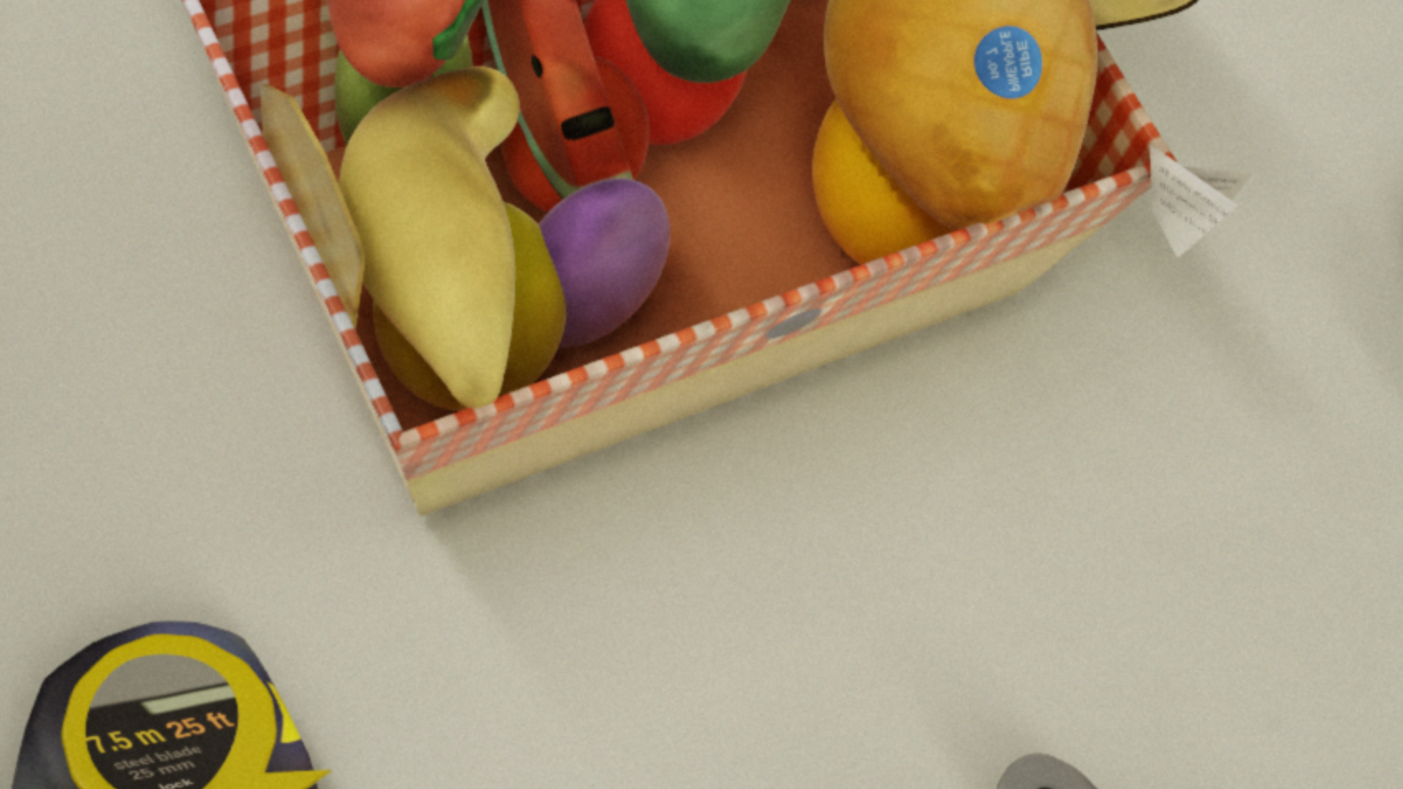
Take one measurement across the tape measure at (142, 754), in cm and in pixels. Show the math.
Physical size ≈ 7.9 cm
Opposite edges: (18, 754), (308, 754)
Apparent size = 308 - 18 = 290 px
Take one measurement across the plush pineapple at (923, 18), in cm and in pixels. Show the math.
Physical size ≈ 8.2 cm
Opposite edges: (825, 17), (1094, 21)
Apparent size = √((1094 - 825)² + (21 - 17)²) = 269 px
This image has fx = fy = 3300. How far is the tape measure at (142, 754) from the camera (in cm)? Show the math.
Distance from the camera = focal length × physical size / apparent size = 3300 × 7.9 / 290 = 89.9 cm
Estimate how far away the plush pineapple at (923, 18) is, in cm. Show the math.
Distance from the camera = focal length × physical size / apparent size = 3300 × 8.2 / 269 = 100.6 cm
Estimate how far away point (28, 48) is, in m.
1.089
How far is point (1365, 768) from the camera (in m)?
1.024
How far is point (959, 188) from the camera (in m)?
0.990
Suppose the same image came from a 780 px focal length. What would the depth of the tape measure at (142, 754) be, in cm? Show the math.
Distance from the camera = focal length × physical size / apparent size = 780 × 7.9 / 290 = 21.2 cm
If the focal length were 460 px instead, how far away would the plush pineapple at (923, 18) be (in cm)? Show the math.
Distance from the camera = focal length × physical size / apparent size = 460 × 8.2 / 269 = 14.0 cm
